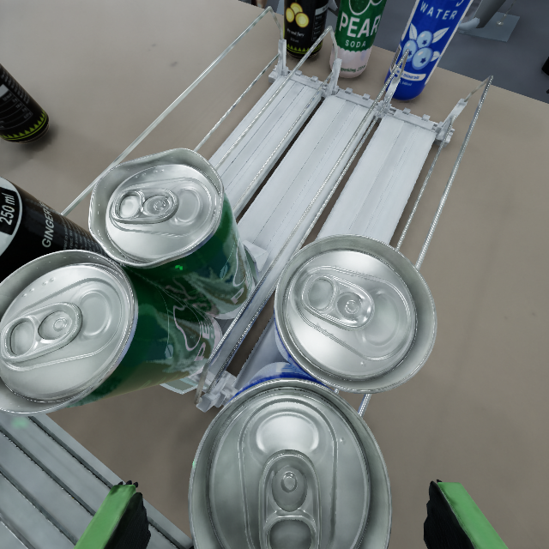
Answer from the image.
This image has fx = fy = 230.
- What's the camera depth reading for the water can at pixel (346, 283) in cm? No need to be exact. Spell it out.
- eight centimetres
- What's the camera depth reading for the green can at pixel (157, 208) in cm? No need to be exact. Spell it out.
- nine centimetres
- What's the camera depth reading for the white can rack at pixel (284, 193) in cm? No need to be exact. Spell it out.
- twenty-five centimetres
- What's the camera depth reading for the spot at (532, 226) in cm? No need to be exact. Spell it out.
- twenty-four centimetres
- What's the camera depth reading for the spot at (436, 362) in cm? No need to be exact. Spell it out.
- twenty centimetres
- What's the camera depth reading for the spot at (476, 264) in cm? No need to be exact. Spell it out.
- twenty-three centimetres
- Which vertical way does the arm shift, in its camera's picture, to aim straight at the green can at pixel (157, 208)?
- up
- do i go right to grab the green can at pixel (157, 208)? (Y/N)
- N
